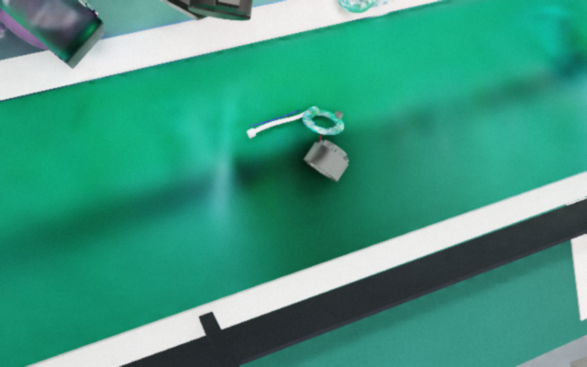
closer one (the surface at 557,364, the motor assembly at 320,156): the motor assembly at 320,156
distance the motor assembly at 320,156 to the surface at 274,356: 30.5 centimetres
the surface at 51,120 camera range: 68.7 centimetres
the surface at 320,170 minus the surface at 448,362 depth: -12.9 centimetres
